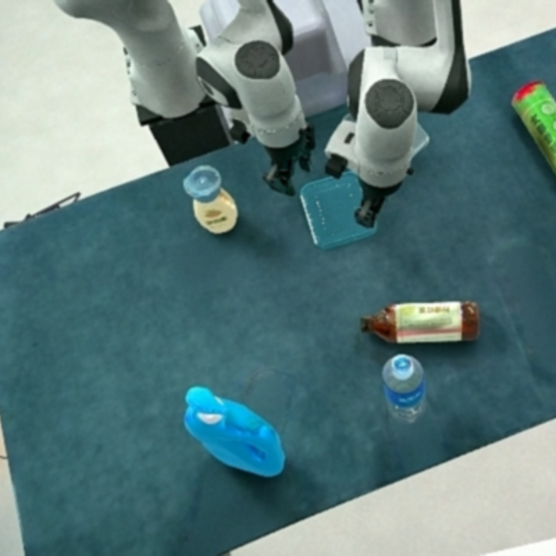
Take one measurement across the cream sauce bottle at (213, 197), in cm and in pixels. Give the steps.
Physical span: about 6.2 cm
Edges: (194, 207), (225, 191)
Span in the image = sqrt((225 - 194)^2 + (207 - 191)^2) = 35 px
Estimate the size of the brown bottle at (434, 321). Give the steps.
Physical span: about 17.4 cm
Edges: (373, 324), (479, 320)
Span in the image = sqrt((479 - 373)^2 + (324 - 320)^2) = 106 px
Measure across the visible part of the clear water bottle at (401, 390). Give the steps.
Physical span: about 6.0 cm
Edges: (385, 392), (425, 388)
Span in the image = sqrt((425 - 385)^2 + (392 - 388)^2) = 40 px
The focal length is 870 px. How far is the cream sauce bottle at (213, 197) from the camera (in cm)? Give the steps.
Depth = focal length * physical span / span in the image = 870 * 6.2 / 35 = 154.1 cm
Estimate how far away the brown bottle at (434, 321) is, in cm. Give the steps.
Depth = focal length * physical span / span in the image = 870 * 17.4 / 106 = 142.8 cm
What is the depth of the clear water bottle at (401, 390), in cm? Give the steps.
Depth = focal length * physical span / span in the image = 870 * 6.0 / 40 = 130.5 cm
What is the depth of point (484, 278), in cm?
152.0
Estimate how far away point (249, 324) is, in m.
1.54
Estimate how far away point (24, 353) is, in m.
1.56
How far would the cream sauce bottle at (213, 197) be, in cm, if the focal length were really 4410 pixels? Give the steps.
Depth = focal length * physical span / span in the image = 4410 * 6.2 / 35 = 781.2 cm
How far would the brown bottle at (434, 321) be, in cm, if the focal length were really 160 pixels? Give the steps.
Depth = focal length * physical span / span in the image = 160 * 17.4 / 106 = 26.3 cm
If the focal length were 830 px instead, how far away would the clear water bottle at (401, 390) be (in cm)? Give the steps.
Depth = focal length * physical span / span in the image = 830 * 6.0 / 40 = 124.5 cm
